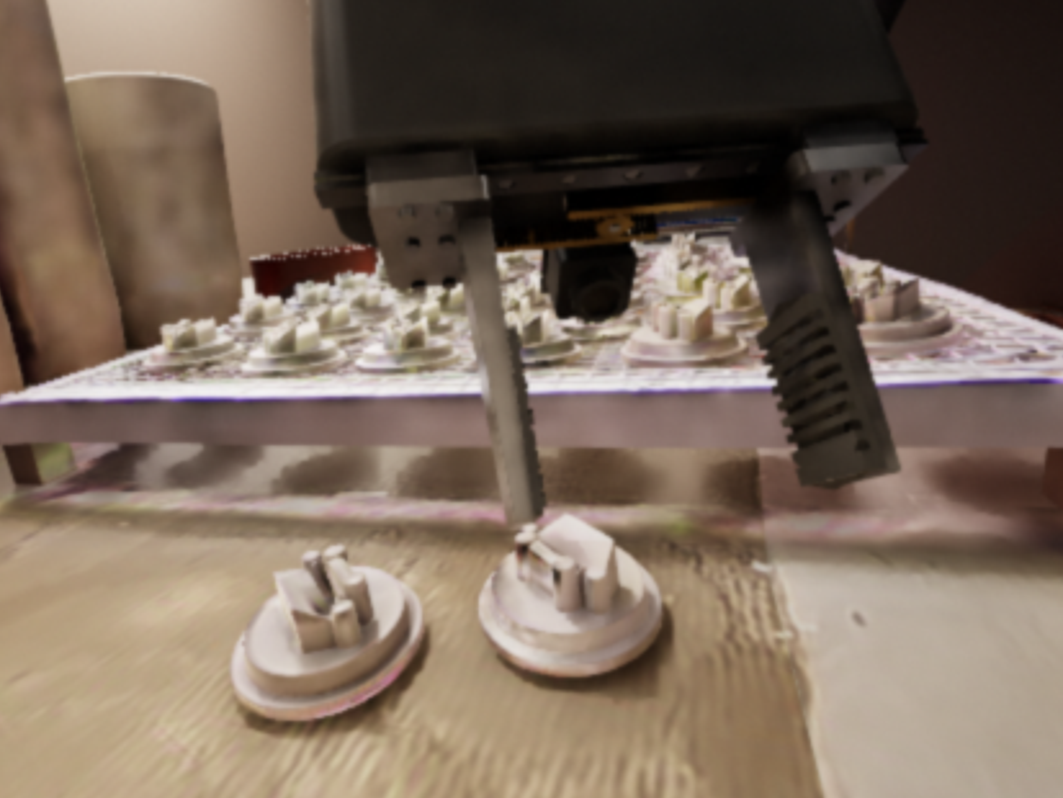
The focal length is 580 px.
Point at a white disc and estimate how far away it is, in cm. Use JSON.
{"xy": [652, 346], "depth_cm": 29.7}
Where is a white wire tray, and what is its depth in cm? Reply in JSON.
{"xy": [979, 402], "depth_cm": 22.7}
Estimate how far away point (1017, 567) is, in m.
0.211
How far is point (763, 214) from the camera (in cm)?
14.4
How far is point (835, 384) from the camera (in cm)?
11.9
